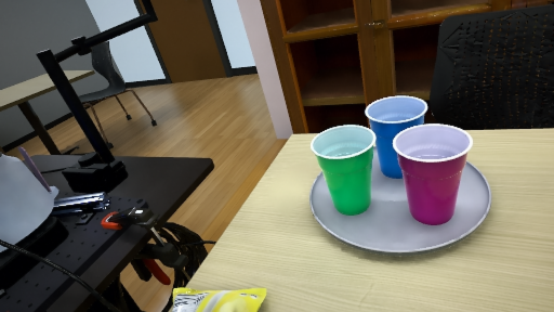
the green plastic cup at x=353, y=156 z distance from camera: 44 cm.
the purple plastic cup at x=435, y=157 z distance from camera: 47 cm.
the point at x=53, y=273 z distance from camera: 47 cm.
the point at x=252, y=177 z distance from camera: 203 cm.
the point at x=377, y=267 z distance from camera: 43 cm.
